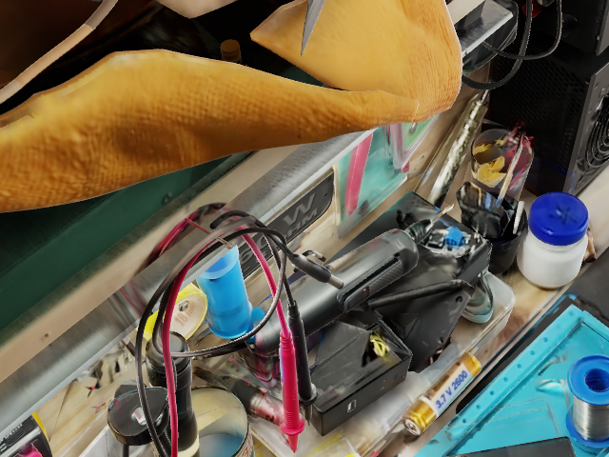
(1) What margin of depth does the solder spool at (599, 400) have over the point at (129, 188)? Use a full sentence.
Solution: The depth offset of the solder spool at (599, 400) relative to the point at (129, 188) is 237 mm.
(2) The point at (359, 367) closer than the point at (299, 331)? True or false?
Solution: False
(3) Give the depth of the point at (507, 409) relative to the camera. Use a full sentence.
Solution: The point at (507, 409) sits 683 mm from the camera.
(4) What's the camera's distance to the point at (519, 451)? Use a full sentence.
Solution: The point at (519, 451) lies at roughly 618 mm from the camera.
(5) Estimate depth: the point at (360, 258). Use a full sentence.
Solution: The camera's distance to the point at (360, 258) comes out to 648 mm.
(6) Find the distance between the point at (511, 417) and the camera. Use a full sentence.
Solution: The depth of the point at (511, 417) is 680 mm.
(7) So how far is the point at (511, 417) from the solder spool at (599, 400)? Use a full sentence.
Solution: As the crow flies, the point at (511, 417) to the solder spool at (599, 400) is 77 mm.
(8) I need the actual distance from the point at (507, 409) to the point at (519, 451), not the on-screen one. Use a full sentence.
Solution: A straight line from the point at (507, 409) to the point at (519, 451) would be 68 mm long.
